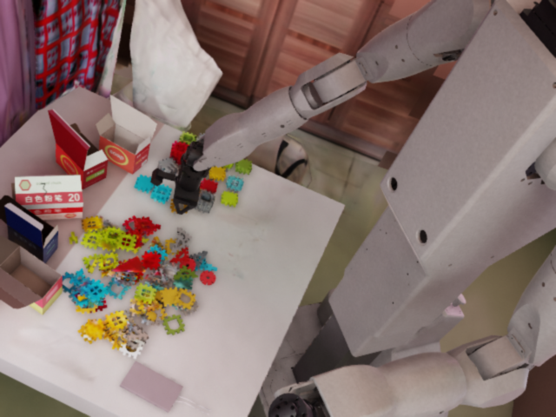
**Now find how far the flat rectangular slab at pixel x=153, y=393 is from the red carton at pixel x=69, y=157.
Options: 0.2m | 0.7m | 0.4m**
0.7m

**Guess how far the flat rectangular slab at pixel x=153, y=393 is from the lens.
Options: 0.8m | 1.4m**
1.4m

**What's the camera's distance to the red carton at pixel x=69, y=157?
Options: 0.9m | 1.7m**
1.7m

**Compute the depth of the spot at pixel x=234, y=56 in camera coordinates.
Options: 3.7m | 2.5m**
2.5m

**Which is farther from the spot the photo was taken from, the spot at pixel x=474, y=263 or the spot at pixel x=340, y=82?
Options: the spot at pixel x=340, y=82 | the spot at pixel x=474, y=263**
the spot at pixel x=340, y=82

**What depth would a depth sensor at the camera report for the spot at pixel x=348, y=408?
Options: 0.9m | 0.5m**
0.9m

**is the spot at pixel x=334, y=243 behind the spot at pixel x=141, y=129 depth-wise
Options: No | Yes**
Yes

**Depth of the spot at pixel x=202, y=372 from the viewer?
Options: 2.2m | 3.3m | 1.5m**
1.5m

